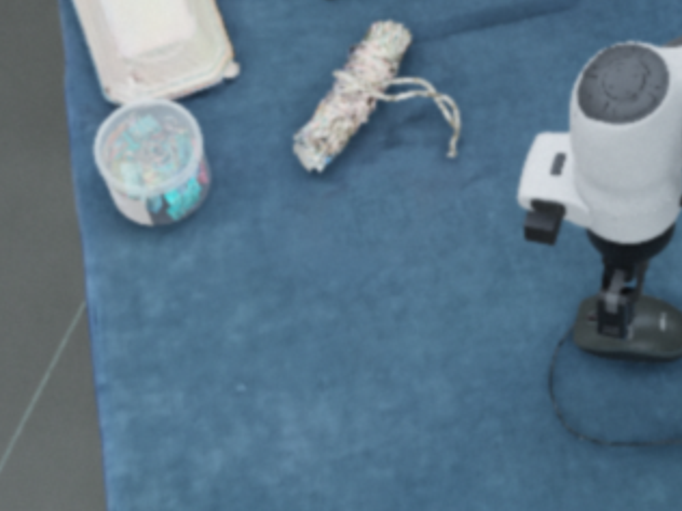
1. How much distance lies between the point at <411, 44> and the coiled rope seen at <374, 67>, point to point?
About 0.05 metres apart.
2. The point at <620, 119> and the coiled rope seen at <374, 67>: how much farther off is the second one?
Around 0.51 metres deeper.
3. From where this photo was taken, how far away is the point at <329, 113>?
Looks like 2.29 metres.
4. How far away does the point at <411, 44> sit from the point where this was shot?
Its depth is about 2.33 metres.
